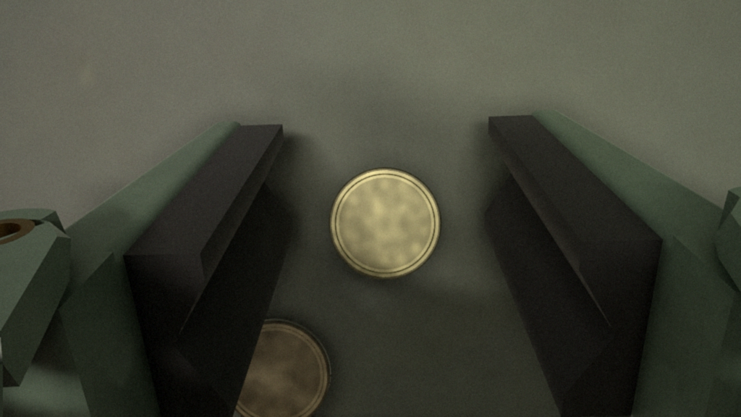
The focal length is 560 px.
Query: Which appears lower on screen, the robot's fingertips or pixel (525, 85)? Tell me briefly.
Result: In the photo, the robot's fingertips appear lower than pixel (525, 85).
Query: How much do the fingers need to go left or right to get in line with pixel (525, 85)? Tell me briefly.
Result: Lining my fingers up with pixel (525, 85) takes a sideways move of 2.8 centimetres right.
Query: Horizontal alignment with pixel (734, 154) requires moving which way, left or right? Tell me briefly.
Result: To line up with pixel (734, 154), the gripper must shift right.
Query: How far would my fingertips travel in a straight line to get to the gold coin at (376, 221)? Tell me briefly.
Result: Distance from the claw tips to the gold coin at (376, 221) is estimated at 1.3 centimetres.
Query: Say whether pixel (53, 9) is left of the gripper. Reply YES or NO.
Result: YES.
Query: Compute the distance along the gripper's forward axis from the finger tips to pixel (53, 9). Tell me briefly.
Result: Along where the gripper points, the separation between its tips and pixel (53, 9) is 2.3 centimetres.
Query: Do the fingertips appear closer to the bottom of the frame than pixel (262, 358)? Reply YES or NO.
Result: NO.
